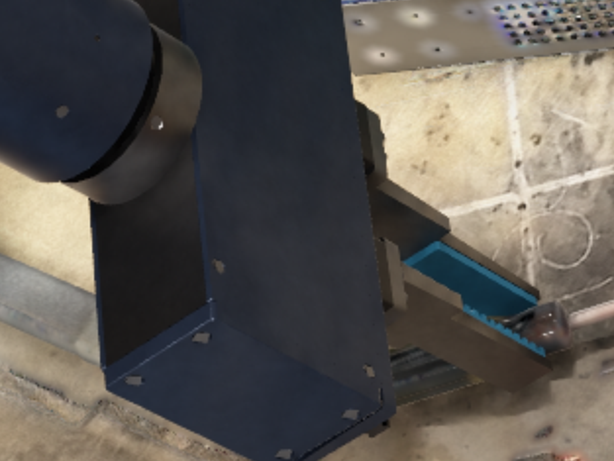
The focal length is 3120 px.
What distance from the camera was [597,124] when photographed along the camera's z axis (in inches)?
41.36

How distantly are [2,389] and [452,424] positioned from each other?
171mm

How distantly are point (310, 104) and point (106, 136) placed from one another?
90 mm

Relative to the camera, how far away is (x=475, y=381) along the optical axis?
989 millimetres

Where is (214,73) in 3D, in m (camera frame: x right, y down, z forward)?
(-0.026, -0.044, 0.885)

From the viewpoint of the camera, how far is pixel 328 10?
3.124 ft

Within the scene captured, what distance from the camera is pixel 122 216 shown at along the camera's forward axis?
87.1 cm

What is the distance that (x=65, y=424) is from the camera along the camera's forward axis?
3.501ft

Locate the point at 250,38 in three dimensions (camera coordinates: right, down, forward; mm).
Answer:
(-16, -56, 909)

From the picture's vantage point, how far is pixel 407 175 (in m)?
1.069

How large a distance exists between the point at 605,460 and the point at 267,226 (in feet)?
0.558

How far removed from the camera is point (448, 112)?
1077mm

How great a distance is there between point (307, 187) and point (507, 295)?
116mm

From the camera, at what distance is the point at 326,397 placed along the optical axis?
860 millimetres

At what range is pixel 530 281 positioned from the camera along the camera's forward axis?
1.027 metres

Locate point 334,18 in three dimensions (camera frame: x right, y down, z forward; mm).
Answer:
(8, -64, 953)
